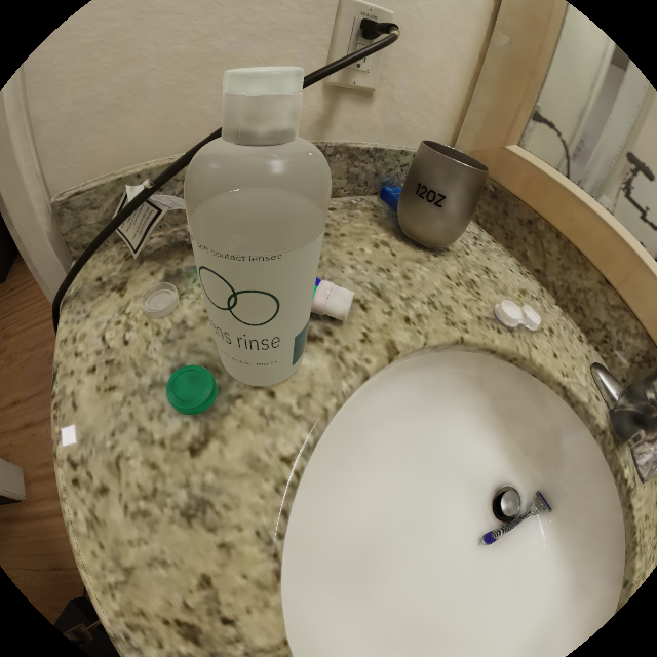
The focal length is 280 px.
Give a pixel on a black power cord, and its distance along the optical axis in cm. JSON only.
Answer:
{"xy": [142, 195], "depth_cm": 14.8}

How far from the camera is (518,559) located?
0.209m

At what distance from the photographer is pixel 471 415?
306mm

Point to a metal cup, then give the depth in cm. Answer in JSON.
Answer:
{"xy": [434, 178], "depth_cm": 22.9}

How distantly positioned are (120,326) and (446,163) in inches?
12.37

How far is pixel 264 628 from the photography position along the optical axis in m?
0.080

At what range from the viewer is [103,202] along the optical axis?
0.188 m

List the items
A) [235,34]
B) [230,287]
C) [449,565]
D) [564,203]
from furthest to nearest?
[564,203]
[449,565]
[235,34]
[230,287]

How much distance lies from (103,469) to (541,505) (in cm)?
47.5

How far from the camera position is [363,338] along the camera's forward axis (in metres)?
0.205

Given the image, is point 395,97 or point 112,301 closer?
point 112,301

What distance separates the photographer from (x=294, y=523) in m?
0.182

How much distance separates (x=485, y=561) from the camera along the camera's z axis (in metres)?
0.211

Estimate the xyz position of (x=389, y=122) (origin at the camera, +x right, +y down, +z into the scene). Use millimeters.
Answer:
(81, -271, 292)

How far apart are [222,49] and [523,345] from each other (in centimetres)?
40.3

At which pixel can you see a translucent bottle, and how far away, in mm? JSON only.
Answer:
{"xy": [267, 261], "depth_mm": 92}

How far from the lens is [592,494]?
191 millimetres

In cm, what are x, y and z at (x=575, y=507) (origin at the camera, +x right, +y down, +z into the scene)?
(32.9, 23.8, 21.0)

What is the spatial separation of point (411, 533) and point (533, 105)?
0.550 metres

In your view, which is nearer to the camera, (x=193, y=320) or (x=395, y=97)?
(x=193, y=320)
